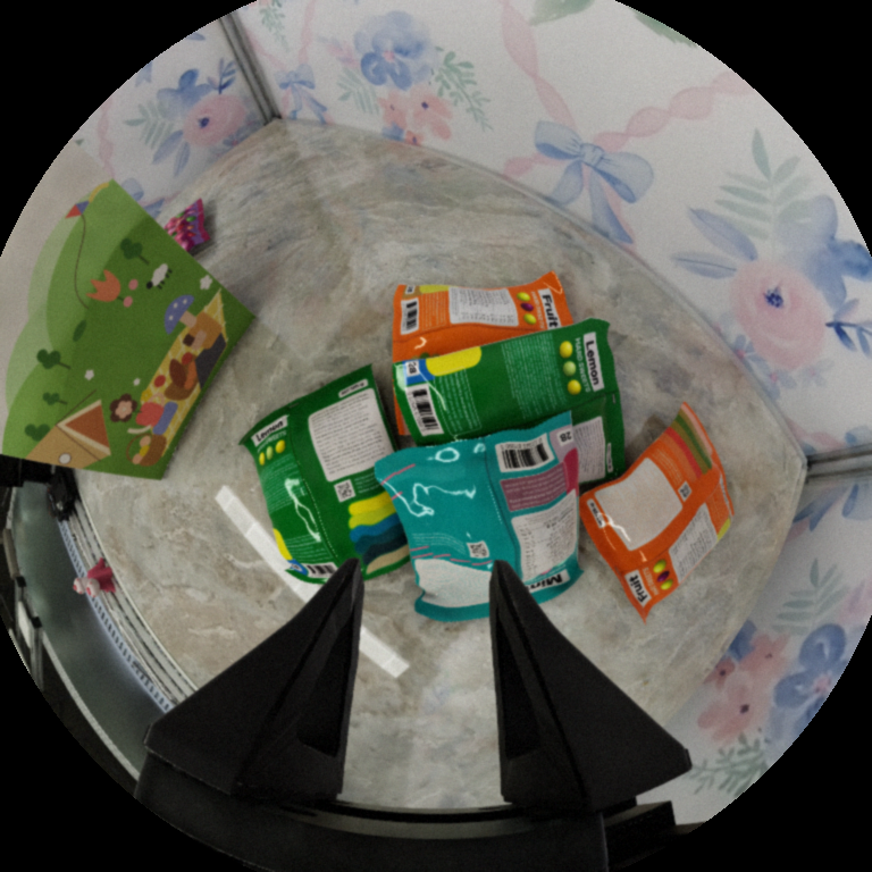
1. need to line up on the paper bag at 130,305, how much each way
22 centimeters to the left, then 10 centimeters up
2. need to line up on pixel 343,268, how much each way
9 centimeters to the left, then 10 centimeters up
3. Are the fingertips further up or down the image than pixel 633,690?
Up
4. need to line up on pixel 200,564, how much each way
24 centimeters to the left, then 15 centimeters down
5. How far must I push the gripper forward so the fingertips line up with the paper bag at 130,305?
11 centimeters
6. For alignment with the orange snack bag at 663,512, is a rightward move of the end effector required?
Yes
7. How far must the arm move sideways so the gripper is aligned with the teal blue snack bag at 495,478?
4 centimeters to the right
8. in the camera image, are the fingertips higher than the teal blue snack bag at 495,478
No
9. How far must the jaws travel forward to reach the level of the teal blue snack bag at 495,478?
9 centimeters
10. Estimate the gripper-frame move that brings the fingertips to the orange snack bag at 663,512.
18 centimeters to the right, then 6 centimeters down, then 9 centimeters forward
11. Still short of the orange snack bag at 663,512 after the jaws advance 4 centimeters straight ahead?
Yes
